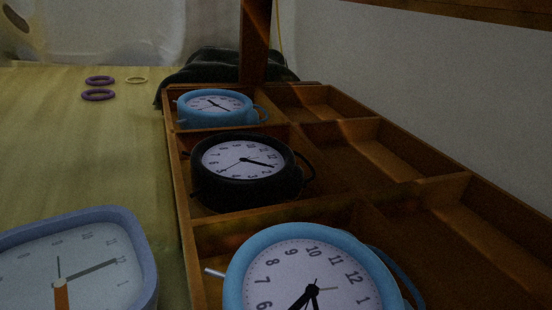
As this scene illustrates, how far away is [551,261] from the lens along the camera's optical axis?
21.6 centimetres

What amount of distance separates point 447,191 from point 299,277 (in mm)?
182

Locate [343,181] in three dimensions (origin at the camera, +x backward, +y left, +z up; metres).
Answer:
(-0.235, -0.054, -0.021)

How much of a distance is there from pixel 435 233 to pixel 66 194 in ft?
1.010

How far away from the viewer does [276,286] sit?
14.7cm

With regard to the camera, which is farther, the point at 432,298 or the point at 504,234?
the point at 504,234

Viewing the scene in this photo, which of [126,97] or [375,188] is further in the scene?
[126,97]

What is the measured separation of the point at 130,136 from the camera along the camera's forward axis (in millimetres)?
343

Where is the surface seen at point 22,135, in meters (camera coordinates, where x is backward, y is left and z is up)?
(-0.322, 0.279, 0.021)

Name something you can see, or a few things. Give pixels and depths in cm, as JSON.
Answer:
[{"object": "black round alarm clock", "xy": [215, 161], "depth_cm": 24.2}, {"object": "purple ring", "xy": [88, 97], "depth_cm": 41.8}]

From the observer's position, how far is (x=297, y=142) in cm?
30.7

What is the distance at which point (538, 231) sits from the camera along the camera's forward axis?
0.726 ft

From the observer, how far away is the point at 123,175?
0.278 m

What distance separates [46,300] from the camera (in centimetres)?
13.8

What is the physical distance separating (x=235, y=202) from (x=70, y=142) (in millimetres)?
226

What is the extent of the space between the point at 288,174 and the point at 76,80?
1.484 ft

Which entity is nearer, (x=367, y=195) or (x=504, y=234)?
(x=367, y=195)

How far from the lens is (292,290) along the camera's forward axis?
0.146 meters
